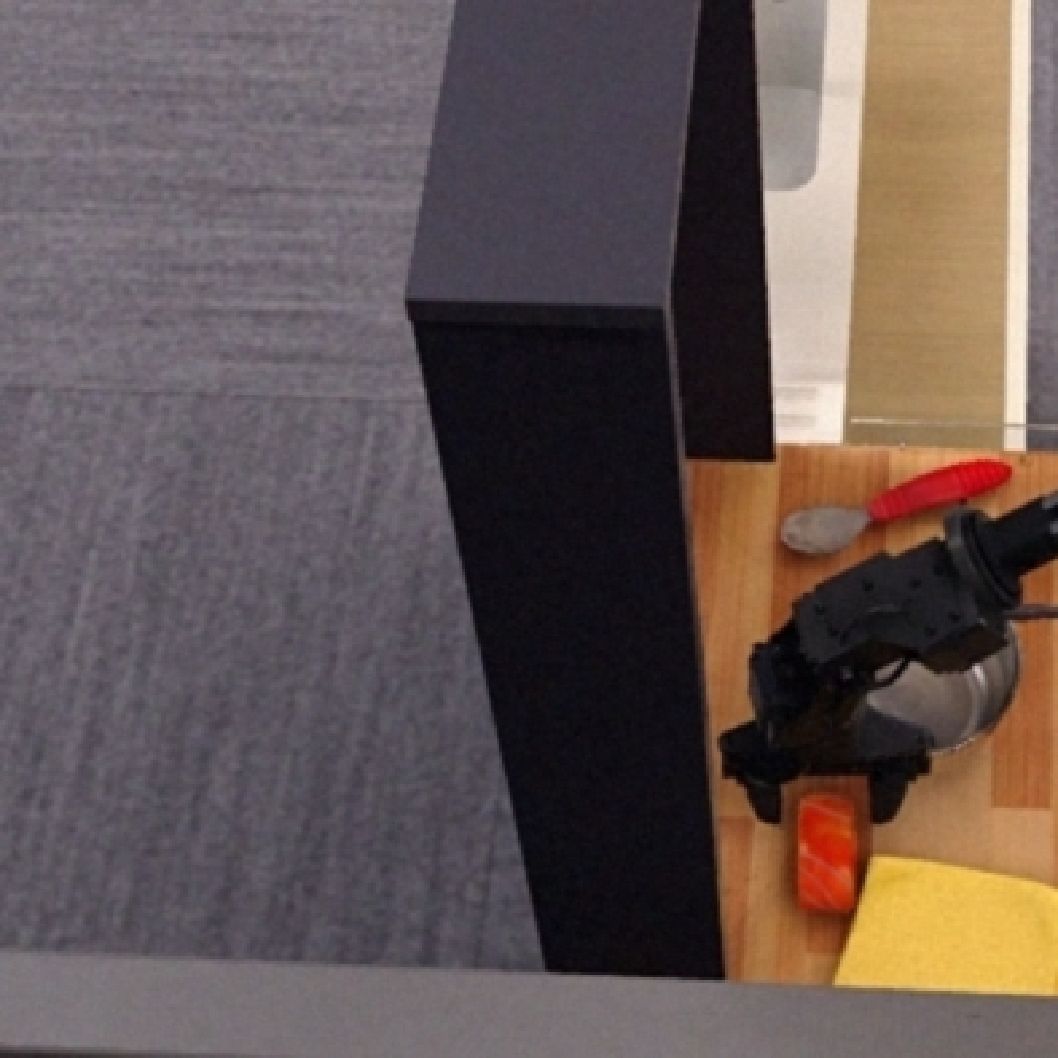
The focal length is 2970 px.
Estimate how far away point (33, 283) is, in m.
2.475
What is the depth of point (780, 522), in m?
1.595
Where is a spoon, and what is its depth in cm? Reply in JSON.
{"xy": [823, 530], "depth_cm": 158.9}
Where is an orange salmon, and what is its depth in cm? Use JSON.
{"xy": [817, 814], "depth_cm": 146.0}
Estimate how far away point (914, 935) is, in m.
1.437
